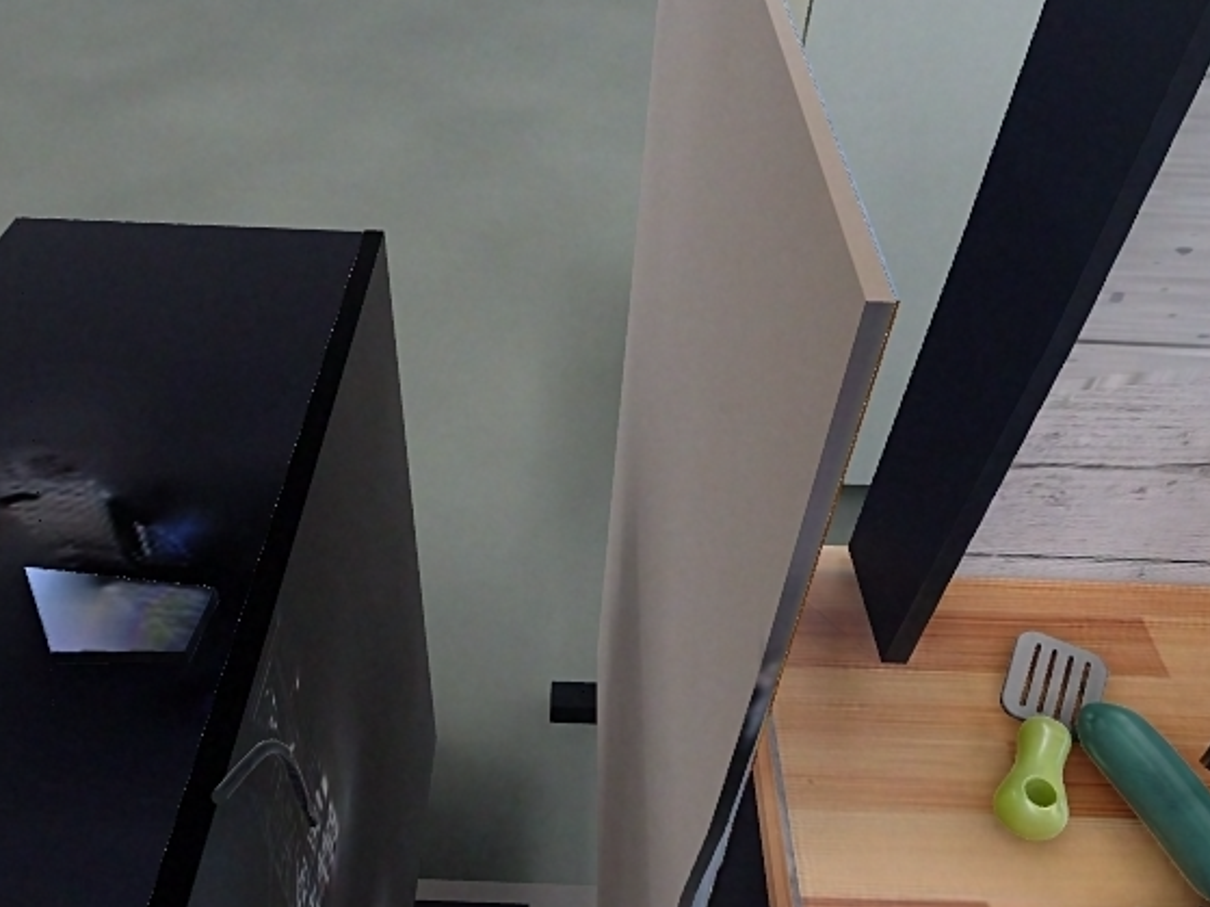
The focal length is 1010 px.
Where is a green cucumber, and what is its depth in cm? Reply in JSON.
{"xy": [1165, 810], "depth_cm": 33.1}
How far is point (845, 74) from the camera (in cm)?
83.2
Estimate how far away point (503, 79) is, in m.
2.04
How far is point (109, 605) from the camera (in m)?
0.37
